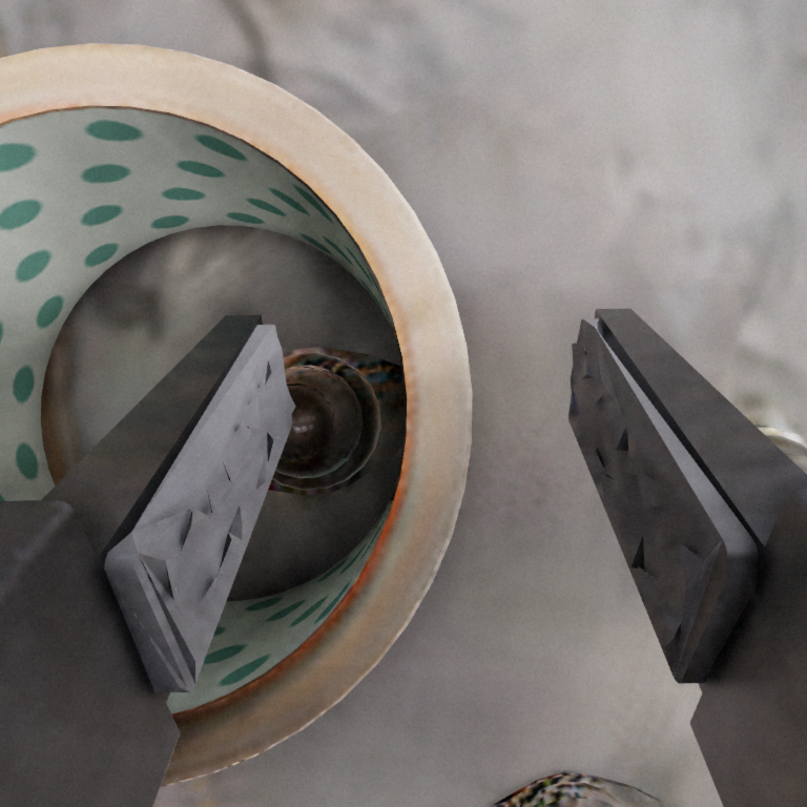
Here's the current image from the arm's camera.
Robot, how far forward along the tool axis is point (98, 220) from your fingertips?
about 3.7 centimetres
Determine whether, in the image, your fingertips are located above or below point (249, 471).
above
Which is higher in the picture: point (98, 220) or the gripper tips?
point (98, 220)
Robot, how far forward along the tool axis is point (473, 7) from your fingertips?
about 7.7 centimetres
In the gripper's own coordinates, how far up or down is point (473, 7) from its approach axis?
4.5 centimetres up
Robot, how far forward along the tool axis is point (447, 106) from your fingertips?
about 6.6 centimetres
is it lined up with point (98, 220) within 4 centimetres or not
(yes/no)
no
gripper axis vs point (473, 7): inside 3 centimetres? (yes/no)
no
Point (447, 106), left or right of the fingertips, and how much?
0.4 centimetres right
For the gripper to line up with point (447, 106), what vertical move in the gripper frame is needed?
2.7 centimetres up
